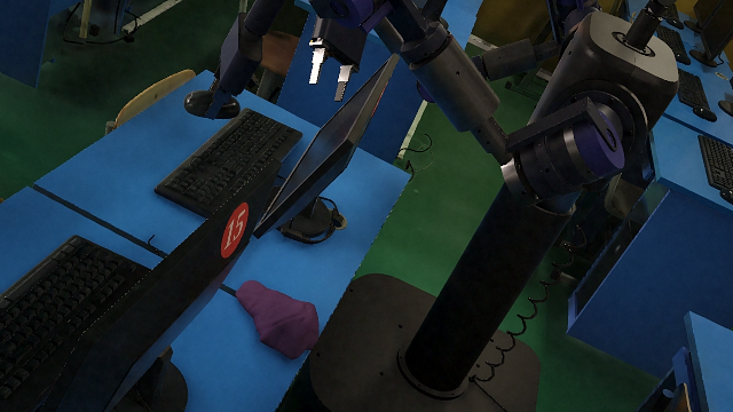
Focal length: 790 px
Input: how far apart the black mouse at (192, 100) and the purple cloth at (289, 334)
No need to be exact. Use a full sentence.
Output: The black mouse at (192, 100) and the purple cloth at (289, 334) sit about 0.5 meters from each other.
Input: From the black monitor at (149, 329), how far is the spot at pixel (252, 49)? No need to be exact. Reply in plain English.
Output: Straight-line distance, the black monitor at (149, 329) to the spot at pixel (252, 49): 0.7 meters.
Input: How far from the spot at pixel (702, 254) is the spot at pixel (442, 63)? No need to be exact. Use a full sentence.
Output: The spot at pixel (702, 254) lies at a distance from the spot at pixel (442, 63) of about 2.0 meters.
